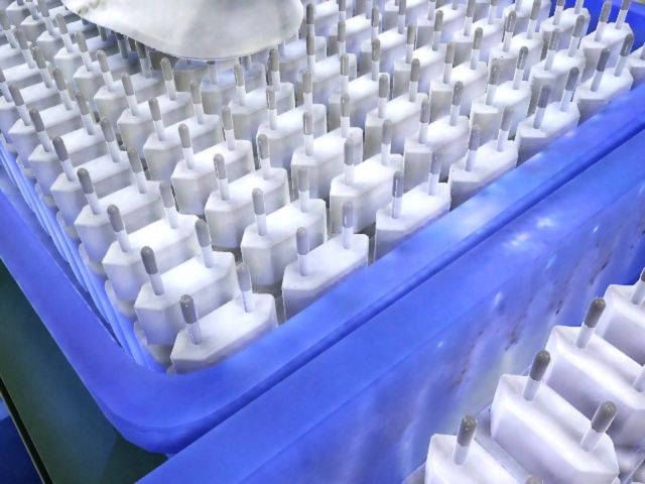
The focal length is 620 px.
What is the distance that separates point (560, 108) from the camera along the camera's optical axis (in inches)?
10.23

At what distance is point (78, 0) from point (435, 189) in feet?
0.656

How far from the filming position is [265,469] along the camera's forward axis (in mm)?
155

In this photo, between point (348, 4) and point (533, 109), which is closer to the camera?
point (533, 109)

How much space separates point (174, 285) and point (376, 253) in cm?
7.1

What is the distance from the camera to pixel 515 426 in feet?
0.542

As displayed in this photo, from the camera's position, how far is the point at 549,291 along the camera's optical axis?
0.735 feet

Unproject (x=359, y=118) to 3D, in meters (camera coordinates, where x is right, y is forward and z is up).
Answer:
(0.017, 0.280, 0.055)

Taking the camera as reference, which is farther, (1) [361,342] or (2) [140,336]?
(2) [140,336]

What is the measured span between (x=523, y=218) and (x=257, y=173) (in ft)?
0.323

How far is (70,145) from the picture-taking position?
25.5cm

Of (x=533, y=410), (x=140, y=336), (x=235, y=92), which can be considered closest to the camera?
(x=533, y=410)

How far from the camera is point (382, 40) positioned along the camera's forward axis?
310 mm

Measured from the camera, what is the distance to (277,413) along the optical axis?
163 mm

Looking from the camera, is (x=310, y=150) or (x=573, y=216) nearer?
(x=573, y=216)

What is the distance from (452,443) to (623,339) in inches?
2.78

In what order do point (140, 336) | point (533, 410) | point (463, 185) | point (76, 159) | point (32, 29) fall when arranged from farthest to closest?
point (32, 29) → point (76, 159) → point (463, 185) → point (140, 336) → point (533, 410)

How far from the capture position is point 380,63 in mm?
307

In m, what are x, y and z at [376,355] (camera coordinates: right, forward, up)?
(0.015, 0.175, -0.032)

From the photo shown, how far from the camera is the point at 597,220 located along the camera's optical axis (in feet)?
0.713

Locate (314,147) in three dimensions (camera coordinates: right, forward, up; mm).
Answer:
(-3, 248, 38)

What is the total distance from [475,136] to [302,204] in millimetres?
66

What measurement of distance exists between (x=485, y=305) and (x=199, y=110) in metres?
0.142
